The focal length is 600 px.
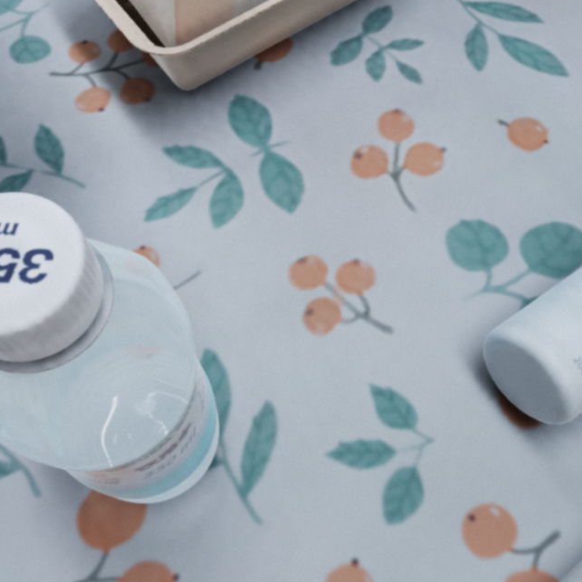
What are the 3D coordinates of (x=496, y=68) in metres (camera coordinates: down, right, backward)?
(-0.127, 0.118, -0.354)

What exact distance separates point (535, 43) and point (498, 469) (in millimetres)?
252

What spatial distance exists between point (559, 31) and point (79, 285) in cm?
36.2

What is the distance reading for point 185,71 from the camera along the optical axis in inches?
12.37

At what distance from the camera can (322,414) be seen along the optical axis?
264mm

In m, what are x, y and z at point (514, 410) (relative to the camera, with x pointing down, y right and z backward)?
(0.054, 0.101, -0.269)

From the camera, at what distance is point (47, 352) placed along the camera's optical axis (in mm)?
112

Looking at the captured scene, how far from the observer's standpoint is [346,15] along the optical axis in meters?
0.367

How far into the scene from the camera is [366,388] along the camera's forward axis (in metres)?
0.270

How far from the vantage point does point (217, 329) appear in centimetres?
27.9

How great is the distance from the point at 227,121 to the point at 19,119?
0.369 ft

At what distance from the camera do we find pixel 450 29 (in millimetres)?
365

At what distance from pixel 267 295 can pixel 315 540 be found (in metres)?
0.113

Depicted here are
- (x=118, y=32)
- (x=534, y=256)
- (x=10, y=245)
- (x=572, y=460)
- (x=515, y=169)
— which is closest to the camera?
(x=10, y=245)

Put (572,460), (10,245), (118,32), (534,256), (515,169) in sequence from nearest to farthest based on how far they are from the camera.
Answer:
(10,245), (572,460), (534,256), (515,169), (118,32)

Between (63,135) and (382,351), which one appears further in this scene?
(63,135)

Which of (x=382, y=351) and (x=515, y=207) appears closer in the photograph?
(x=382, y=351)

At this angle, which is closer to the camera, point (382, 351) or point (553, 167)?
point (382, 351)

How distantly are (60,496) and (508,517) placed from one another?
18.9 centimetres

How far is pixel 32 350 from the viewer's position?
0.109 m

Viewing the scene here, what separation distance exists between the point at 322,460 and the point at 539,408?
94 mm

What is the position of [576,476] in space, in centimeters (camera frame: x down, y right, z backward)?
(8.1, 12.4, -25.8)

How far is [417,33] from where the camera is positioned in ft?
1.191
